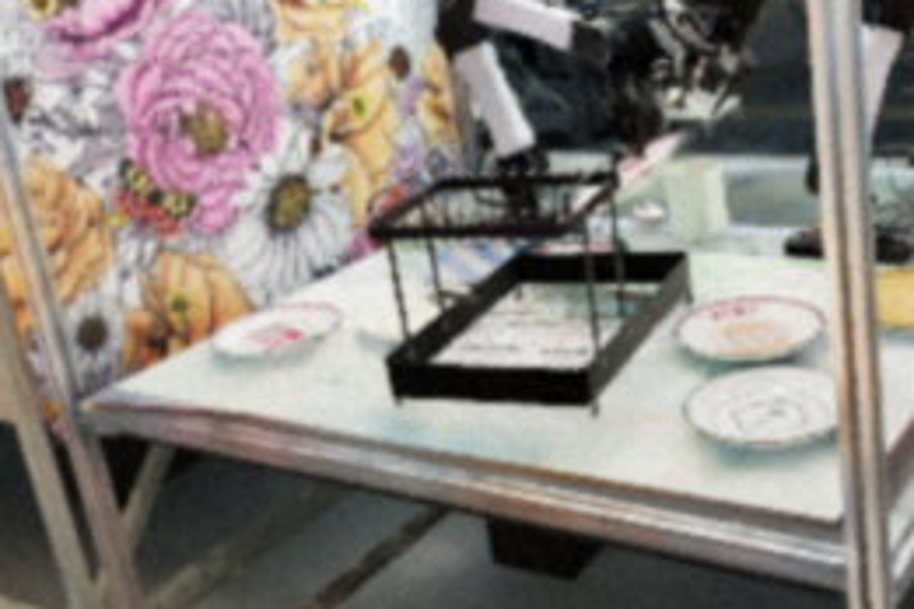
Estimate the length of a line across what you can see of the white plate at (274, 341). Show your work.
Actual size ≈ 20.0 cm
Edges: (210, 343), (343, 317)
Size in pixels = √((343 − 210)² + (343 − 317)²) = 136 px
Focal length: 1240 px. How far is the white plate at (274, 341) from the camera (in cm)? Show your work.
Distance from the camera = focal length × actual size ÷ size in pixels = 1240 × 20.0 ÷ 136 = 182.4 cm
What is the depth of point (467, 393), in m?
1.528
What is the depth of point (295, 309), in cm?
195.5
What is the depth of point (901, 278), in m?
1.733
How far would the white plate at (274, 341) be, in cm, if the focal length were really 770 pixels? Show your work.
Distance from the camera = focal length × actual size ÷ size in pixels = 770 × 20.0 ÷ 136 = 113.2 cm
